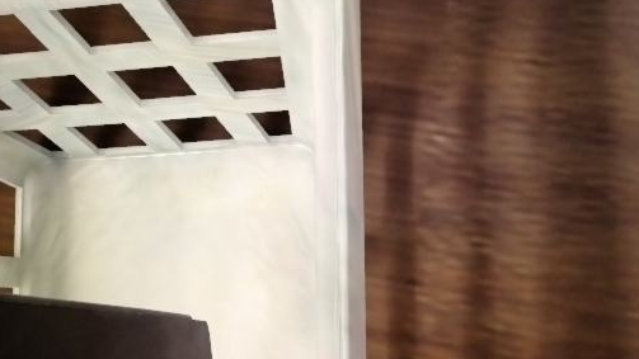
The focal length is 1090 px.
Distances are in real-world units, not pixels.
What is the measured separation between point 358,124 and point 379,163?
0.059 meters

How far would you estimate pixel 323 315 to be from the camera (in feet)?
0.449

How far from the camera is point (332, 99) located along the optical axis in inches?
5.51

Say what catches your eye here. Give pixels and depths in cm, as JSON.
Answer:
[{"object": "white basket", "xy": [156, 223], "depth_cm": 20.2}]

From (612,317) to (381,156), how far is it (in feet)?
0.160

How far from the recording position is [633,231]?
180mm

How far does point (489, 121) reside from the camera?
189 millimetres

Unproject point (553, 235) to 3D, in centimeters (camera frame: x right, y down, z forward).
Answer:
(4.0, 1.0, 18.4)

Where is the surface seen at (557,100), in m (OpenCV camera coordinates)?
(0.041, -0.014, 0.187)

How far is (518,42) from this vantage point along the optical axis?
0.622 feet

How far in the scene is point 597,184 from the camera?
7.20 inches

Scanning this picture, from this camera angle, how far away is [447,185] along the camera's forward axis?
0.623 ft

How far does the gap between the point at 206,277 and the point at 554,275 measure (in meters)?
0.062

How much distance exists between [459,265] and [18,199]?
0.278ft

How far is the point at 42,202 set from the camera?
0.209 metres
